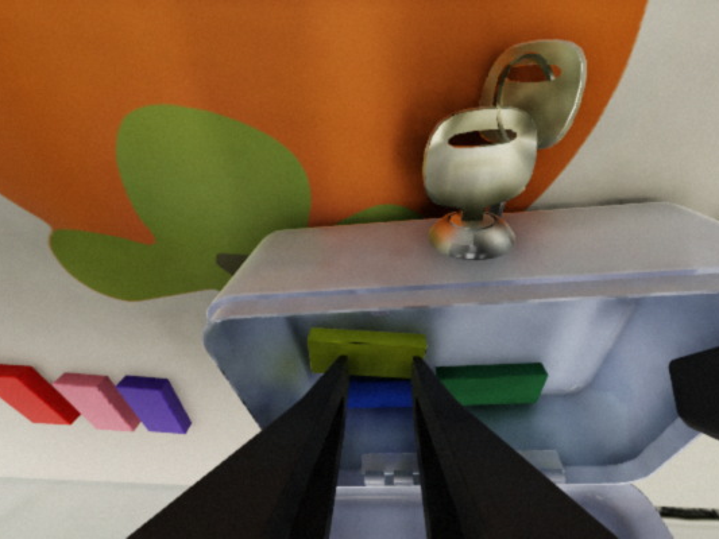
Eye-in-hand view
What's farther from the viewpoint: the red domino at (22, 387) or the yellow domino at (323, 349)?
the red domino
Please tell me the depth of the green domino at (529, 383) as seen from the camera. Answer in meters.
~0.105 m
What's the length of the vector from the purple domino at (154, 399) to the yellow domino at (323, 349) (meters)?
~0.101 m
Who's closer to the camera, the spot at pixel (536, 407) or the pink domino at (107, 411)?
the spot at pixel (536, 407)
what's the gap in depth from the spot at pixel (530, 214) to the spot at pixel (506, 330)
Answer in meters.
~0.030 m
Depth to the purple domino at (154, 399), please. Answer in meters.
~0.142 m
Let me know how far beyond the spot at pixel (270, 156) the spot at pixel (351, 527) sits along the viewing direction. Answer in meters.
~0.034 m
